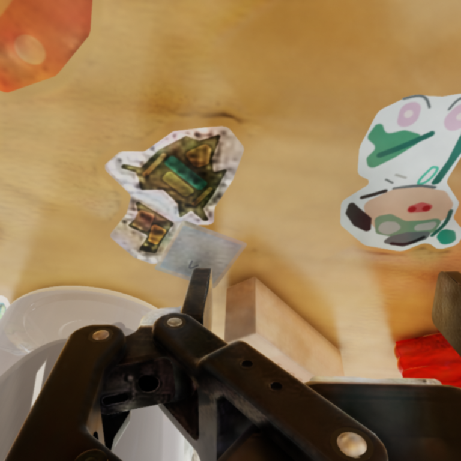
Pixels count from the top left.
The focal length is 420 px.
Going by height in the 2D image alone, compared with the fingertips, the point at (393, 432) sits lower.
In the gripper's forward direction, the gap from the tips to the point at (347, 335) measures 2 centimetres.
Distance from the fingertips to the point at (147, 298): 7 centimetres.
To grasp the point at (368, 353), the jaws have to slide right.
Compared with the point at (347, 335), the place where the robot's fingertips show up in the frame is higher.
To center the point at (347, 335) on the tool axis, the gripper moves 2 centimetres to the right and 4 centimetres down.
